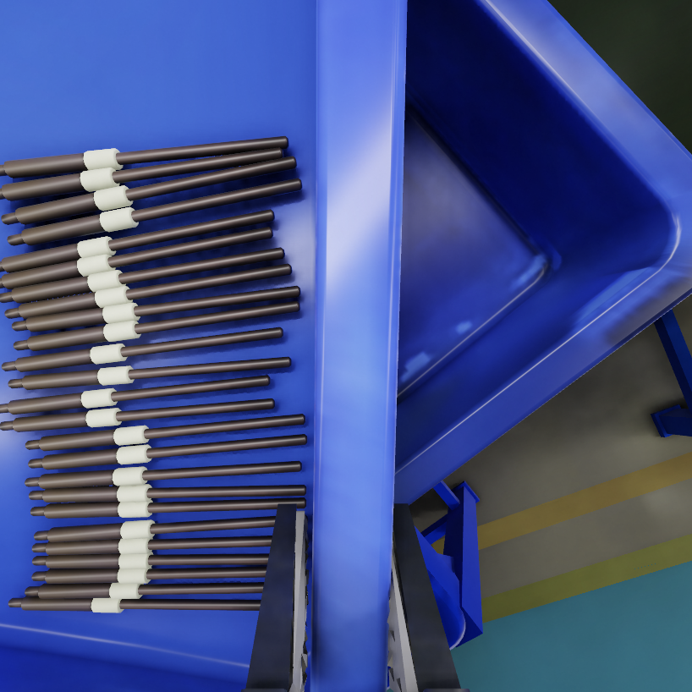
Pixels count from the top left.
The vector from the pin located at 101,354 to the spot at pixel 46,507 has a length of 5.3 cm.
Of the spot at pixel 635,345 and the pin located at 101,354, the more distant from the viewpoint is the spot at pixel 635,345.
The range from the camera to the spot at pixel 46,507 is 12.8 cm.
